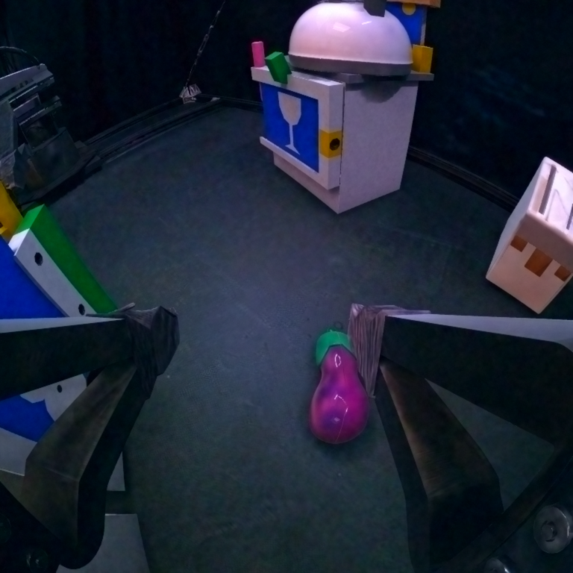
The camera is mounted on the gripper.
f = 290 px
closer one? the white boxy cabinet seen at (31, 237) / the spot at pixel (299, 39) The white boxy cabinet seen at (31, 237).
What is the depth value of the white domed container seen at (371, 45)? 17.6 cm.
Give an estimate of the distance between the spot at pixel (299, 39) and the white domed container seen at (371, 45). 6.5 cm.
Compared with the dishwasher seen at (370, 157), is the purple eggplant toy seen at (336, 409) farther from the camera? No.
Measure the white boxy cabinet seen at (31, 237) to the purple eggplant toy seen at (336, 409), straight line. 19.9 cm.
Taking the spot at pixel (335, 527) as the closer one, how much farther is the spot at pixel (139, 182)? 26.4 cm.
